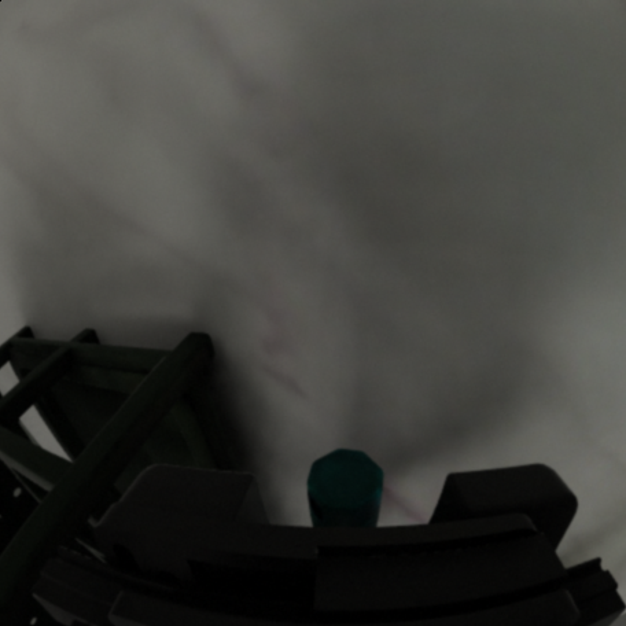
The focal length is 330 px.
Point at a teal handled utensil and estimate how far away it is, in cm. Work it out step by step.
Location: (337, 490)
Edge pixels: (307, 487), (383, 487)
Size in the image = 383 - 307 = 76 px
True size: about 2.2 cm
Depth = focal length * true size / size in the image = 330 * 2.2 / 76 = 9.6 cm
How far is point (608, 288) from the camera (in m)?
0.090
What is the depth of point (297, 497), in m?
0.189
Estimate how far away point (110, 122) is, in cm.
9.1
